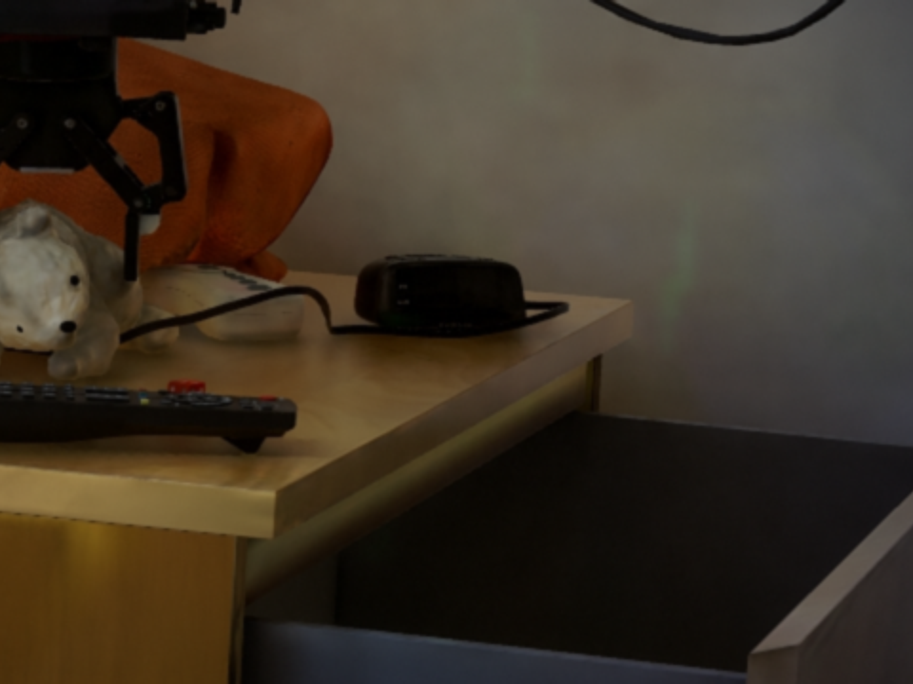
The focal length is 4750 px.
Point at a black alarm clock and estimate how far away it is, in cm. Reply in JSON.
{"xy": [390, 299], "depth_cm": 281.1}
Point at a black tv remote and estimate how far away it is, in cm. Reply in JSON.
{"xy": [6, 409], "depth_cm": 233.0}
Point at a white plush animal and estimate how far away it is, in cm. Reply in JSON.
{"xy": [69, 284], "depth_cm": 253.2}
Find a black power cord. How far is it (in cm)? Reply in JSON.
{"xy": [373, 329], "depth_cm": 280.1}
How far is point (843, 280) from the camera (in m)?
3.05
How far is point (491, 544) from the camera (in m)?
3.02
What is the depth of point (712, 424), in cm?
298.0
